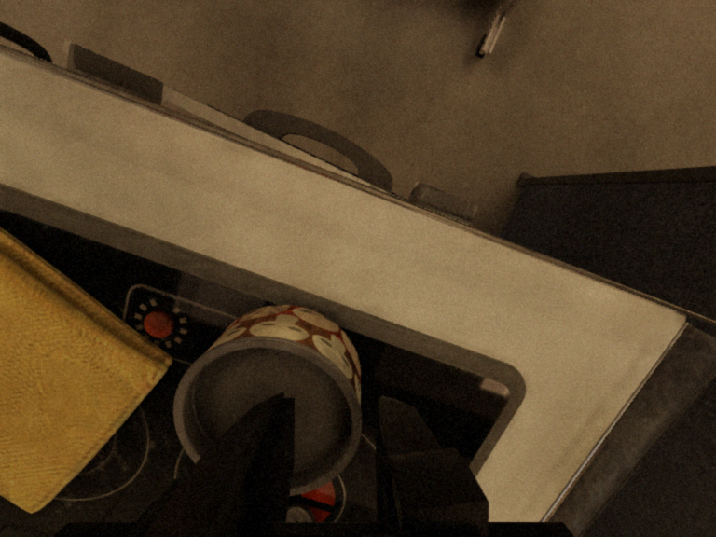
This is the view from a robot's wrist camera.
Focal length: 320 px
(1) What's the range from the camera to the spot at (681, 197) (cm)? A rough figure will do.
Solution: 36 centimetres.
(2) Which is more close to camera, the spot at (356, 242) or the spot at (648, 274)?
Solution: The spot at (356, 242).
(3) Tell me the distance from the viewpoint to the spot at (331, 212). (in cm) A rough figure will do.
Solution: 13 centimetres.
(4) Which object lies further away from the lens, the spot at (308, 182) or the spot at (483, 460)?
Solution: The spot at (483, 460).
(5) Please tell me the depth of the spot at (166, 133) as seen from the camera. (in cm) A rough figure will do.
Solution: 12 centimetres.
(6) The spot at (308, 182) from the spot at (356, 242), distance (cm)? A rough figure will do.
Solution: 3 centimetres.
